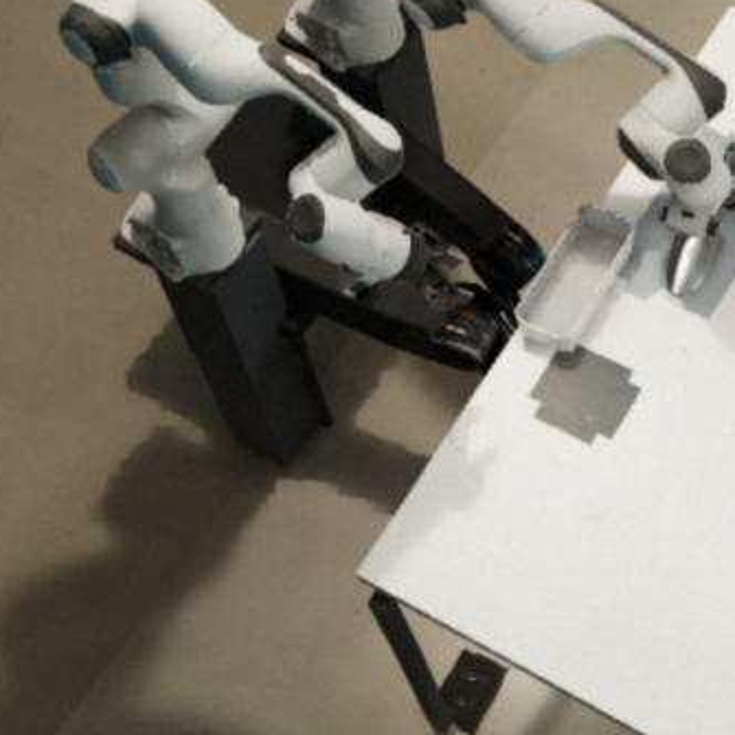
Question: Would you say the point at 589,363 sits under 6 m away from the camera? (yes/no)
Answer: yes

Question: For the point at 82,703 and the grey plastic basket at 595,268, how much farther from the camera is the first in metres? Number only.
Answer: 0.58

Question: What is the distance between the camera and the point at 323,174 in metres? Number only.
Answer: 2.81

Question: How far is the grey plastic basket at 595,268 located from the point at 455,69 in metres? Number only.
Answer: 1.28

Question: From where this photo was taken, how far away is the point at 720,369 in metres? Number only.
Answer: 3.17

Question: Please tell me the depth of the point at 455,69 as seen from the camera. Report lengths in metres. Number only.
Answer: 4.44

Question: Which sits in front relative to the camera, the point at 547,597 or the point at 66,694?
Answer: point at 547,597

